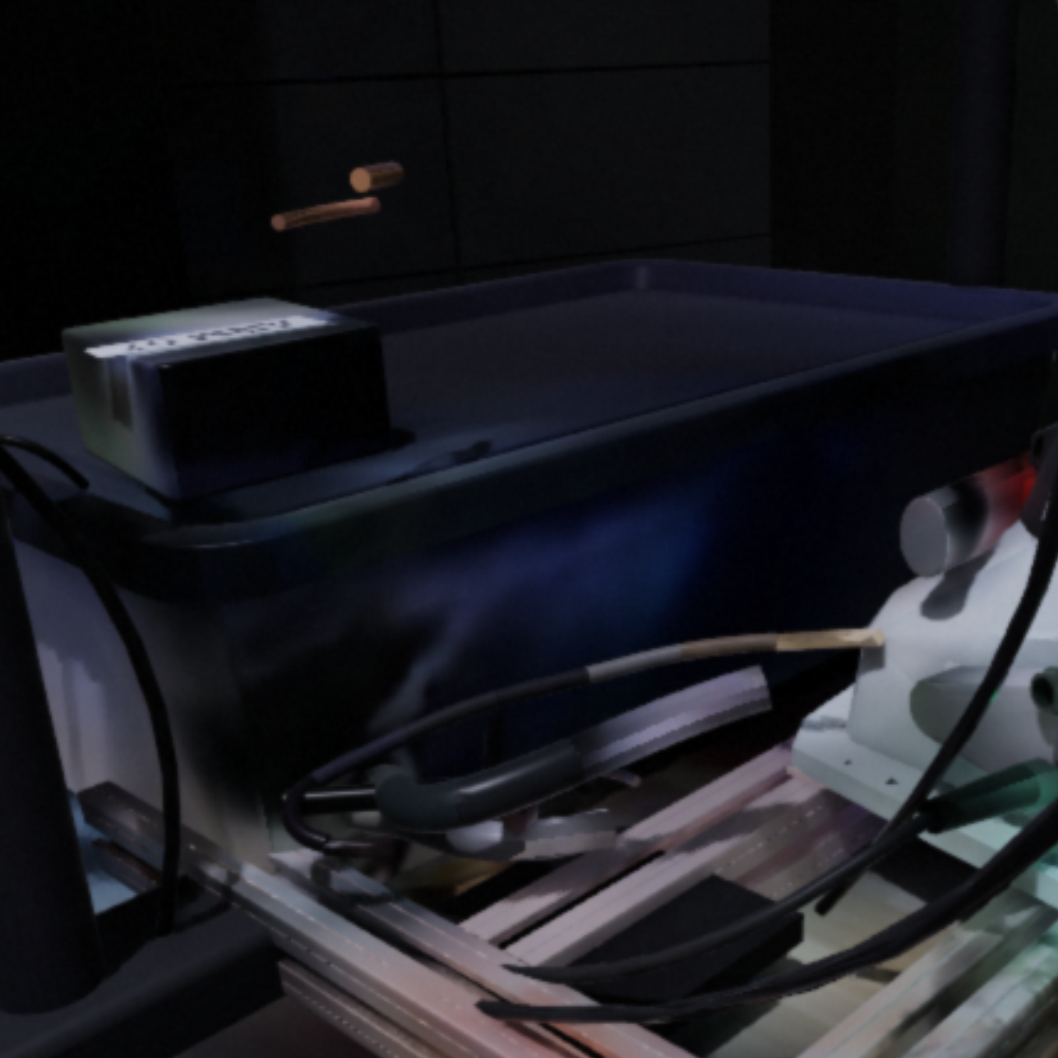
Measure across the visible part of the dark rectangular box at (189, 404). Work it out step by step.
True size ≈ 13.4 cm
Edges: (79, 422), (384, 373)
Apparent size = sqrt((384 - 79)^2 + (422 - 373)^2) = 309 px
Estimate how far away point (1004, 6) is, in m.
0.81
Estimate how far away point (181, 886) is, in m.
0.52
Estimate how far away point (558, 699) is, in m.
0.60
